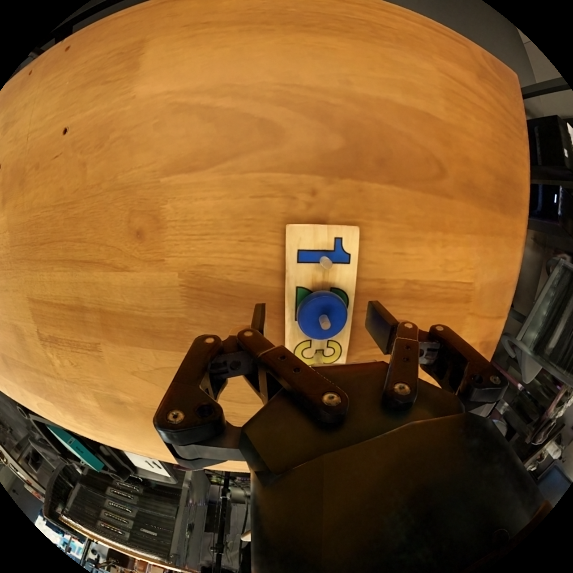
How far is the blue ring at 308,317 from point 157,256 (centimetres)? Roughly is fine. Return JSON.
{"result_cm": 13}
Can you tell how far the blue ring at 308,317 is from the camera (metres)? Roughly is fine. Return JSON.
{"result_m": 0.17}
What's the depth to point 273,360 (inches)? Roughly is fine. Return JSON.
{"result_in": 3}
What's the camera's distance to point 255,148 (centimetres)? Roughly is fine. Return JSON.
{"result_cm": 15}
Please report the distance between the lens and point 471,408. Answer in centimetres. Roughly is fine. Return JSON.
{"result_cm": 7}
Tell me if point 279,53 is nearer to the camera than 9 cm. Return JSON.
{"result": false}
